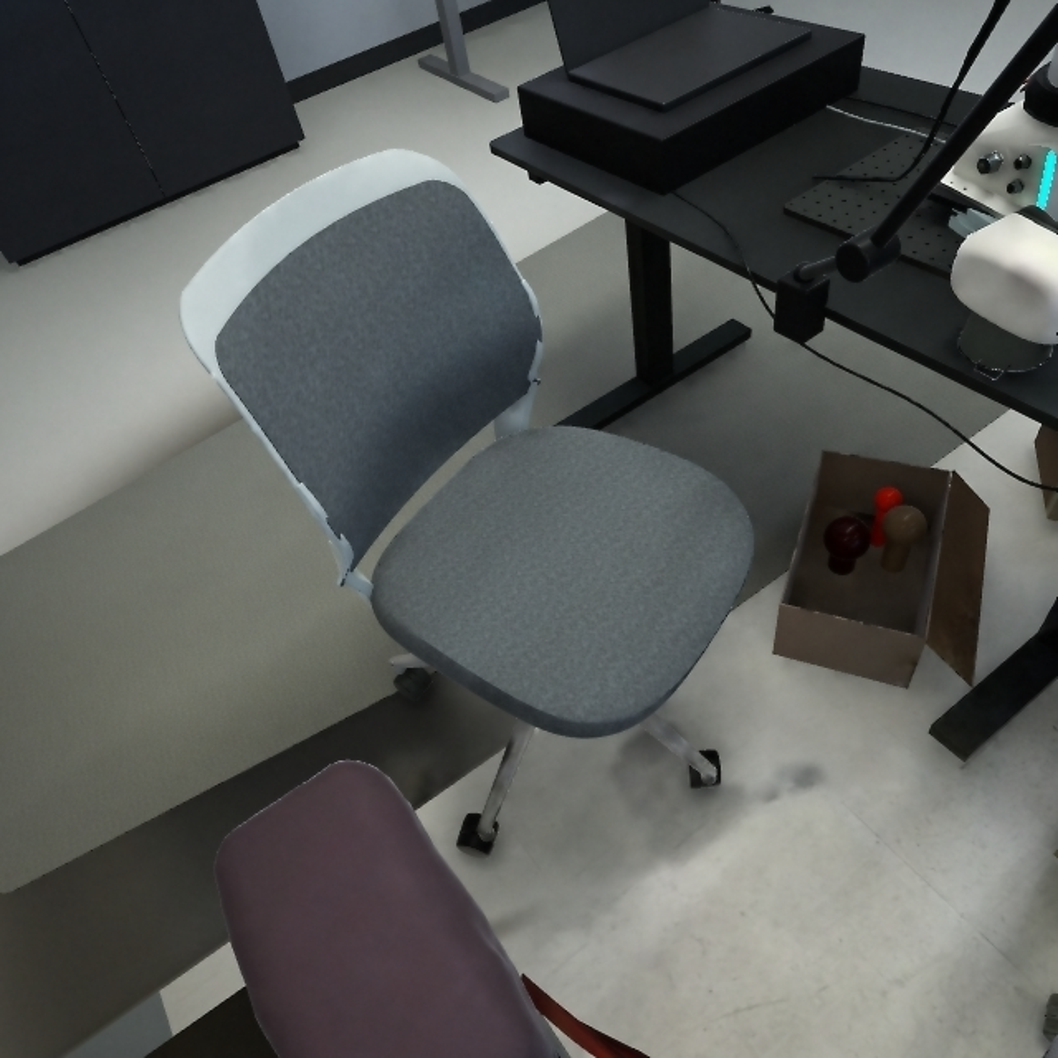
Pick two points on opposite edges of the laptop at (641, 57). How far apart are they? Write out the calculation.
True size ≈ 34.7 cm
Opposite edges: (562, 57), (775, 57)
Apparent size = 775 - 562 = 213 px
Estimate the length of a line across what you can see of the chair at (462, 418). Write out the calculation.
True size ≈ 78.2 cm
Opposite edges: (330, 171), (628, 728)
Apparent size = √((628 - 330)² + (728 - 171)²) = 632 px
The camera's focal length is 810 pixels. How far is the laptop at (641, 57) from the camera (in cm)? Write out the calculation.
Distance from the camera = focal length · true size / apparent size = 810 · 34.7 / 213 = 132.0 cm
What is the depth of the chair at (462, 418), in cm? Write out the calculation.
Distance from the camera = focal length · true size / apparent size = 810 · 78.2 / 632 = 100.2 cm
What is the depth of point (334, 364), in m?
1.00
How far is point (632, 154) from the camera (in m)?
1.26
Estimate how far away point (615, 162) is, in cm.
130.0
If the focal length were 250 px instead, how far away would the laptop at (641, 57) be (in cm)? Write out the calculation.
Distance from the camera = focal length · true size / apparent size = 250 · 34.7 / 213 = 40.7 cm
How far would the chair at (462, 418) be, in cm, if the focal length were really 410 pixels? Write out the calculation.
Distance from the camera = focal length · true size / apparent size = 410 · 78.2 / 632 = 50.7 cm
